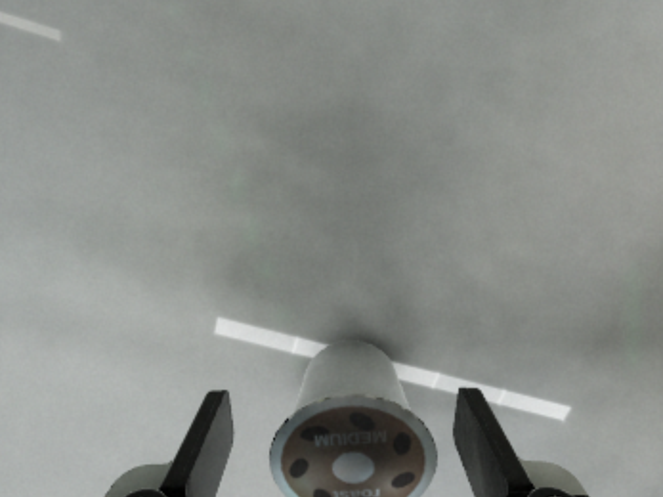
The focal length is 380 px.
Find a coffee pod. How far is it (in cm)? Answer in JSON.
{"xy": [350, 459], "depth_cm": 11.6}
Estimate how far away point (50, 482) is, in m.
0.180
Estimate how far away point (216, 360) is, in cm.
15.5
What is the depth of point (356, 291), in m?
0.143
